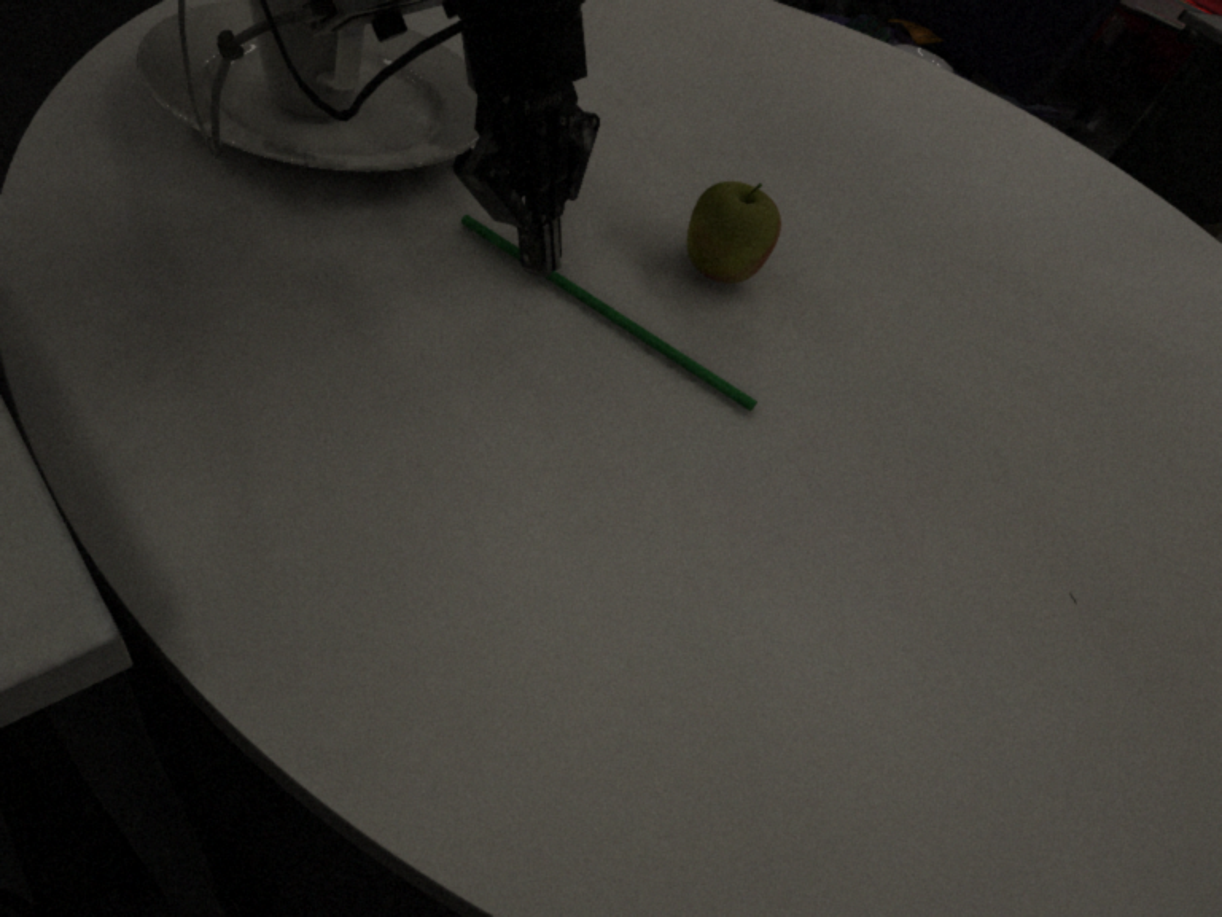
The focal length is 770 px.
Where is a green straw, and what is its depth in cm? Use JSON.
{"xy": [750, 401], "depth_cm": 50.5}
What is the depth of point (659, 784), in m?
0.337
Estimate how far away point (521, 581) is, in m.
0.384
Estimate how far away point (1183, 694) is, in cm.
44.7
